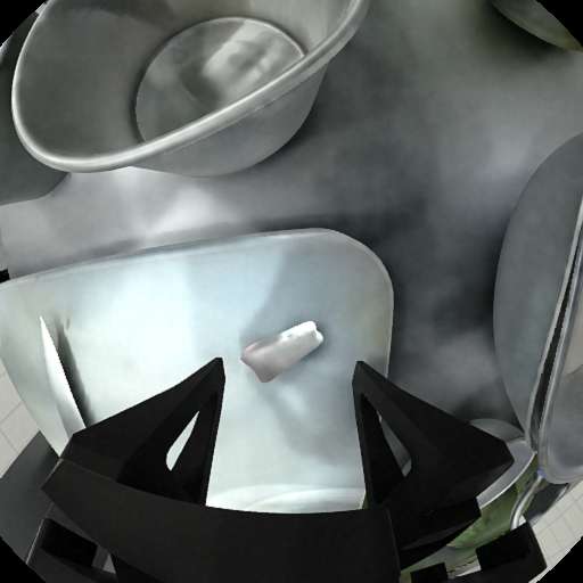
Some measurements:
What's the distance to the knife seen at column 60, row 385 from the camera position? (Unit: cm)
12.7 centimeters from the camera.
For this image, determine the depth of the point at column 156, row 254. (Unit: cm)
That's 11.2 centimeters.
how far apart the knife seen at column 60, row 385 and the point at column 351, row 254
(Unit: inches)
~8.2 inches
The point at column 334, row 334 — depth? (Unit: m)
Estimated at 0.124 meters.
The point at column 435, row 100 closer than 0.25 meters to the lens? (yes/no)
Yes.
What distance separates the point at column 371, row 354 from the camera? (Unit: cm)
Roughly 12.8 centimeters.
